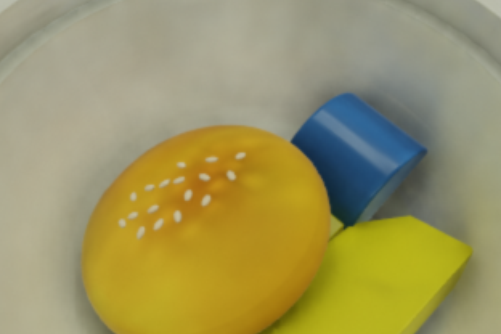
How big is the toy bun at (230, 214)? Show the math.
Actual size ≈ 6.4 cm
Edge pixels: (113, 332), (297, 147)
Apparent size = √((297 - 113)² + (332 - 147)²) = 261 px
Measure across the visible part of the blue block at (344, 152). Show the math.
Actual size ≈ 3.3 cm
Edge pixels: (306, 119), (391, 194)
Apparent size = √((391 - 306)² + (194 - 119)²) = 113 px
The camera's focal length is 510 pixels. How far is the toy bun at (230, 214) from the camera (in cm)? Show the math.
Distance = focal length · actual size / apparent size = 510 · 6.4 / 261 = 12.5 cm
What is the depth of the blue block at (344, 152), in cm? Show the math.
Distance = focal length · actual size / apparent size = 510 · 3.3 / 113 = 14.9 cm
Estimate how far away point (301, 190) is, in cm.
12.3
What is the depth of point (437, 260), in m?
0.133
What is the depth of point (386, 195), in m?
0.149
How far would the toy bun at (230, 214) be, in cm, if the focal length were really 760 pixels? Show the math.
Distance = focal length · actual size / apparent size = 760 · 6.4 / 261 = 18.6 cm
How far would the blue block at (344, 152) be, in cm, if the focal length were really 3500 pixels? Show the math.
Distance = focal length · actual size / apparent size = 3500 · 3.3 / 113 = 102.2 cm
